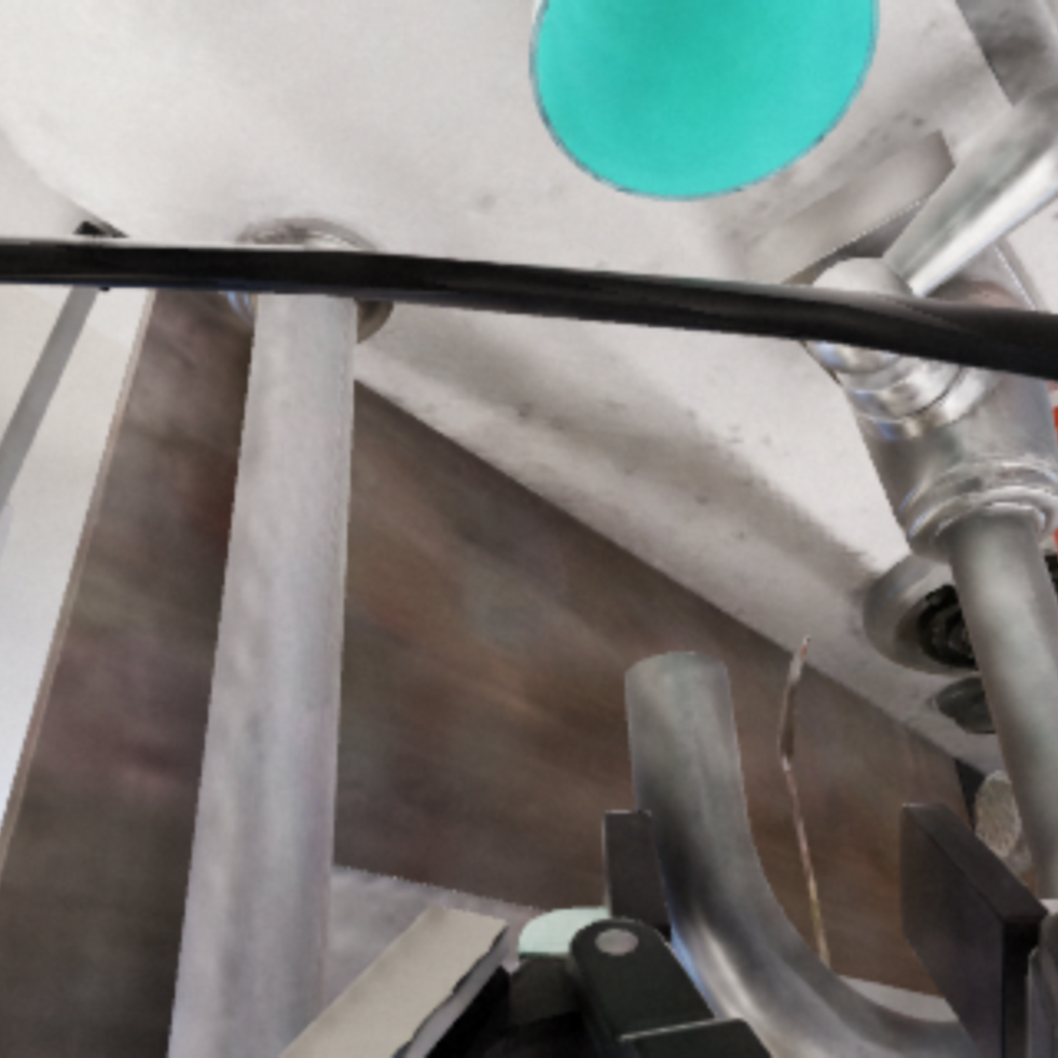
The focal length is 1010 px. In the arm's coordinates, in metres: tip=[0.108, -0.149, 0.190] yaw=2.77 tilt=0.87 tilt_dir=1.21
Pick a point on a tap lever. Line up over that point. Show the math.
Tap lever: at (993, 176)
Spot straight below the gripper: (671, 194)
Offset right in the picture ≈ 0.057 m
Offset up in the picture ≈ 0.027 m
Picture right, in the arm's axes = (cos(yaw), sin(yaw)) = (cos(2.77), sin(2.77)) = (-0.932, 0.363)
Picture up, in the arm's axes = (-sin(yaw), cos(yaw)) = (-0.363, -0.932)
Move = offset right * picture right + offset up * picture up = 0.057 * (-0.932, 0.363) + 0.027 * (-0.363, -0.932) = (-0.063, -0.004) m
Target = tip + move = (0.108, -0.149) + (-0.063, -0.004) = (0.045, -0.153) m
Distance to move = sqrt((-0.063)^2 + (-0.004)^2) = 0.063 m
Lined up already (within 0.02 m)? 0.063 >= 0.02, so no
